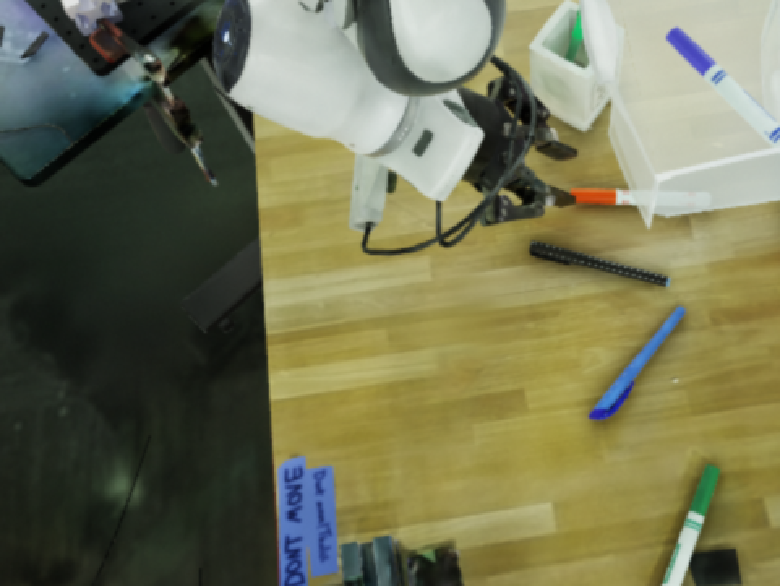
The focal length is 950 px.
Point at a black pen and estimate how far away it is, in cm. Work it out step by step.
Position in the image: (625, 271)
Edges: (582, 259), (669, 281)
Size in the image = sqrt((669 - 582)^2 + (281 - 259)^2) = 90 px
Actual size ≈ 8.5 cm
Distance from the camera = focal length * actual size / size in the image = 950 * 8.5 / 90 = 89.7 cm
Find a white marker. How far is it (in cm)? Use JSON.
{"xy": [683, 547], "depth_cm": 80.4}
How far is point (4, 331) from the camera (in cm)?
173.3
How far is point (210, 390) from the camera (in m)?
1.677
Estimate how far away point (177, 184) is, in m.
1.829
